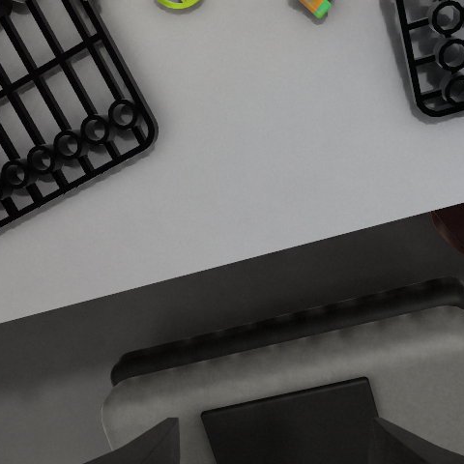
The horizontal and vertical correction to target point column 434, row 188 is 3.0 inches right and 1.6 inches up.
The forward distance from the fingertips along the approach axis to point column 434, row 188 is 5.1 inches.
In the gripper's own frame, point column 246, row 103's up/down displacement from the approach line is 3.0 inches up.
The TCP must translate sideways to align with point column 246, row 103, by 0.3 inches left.
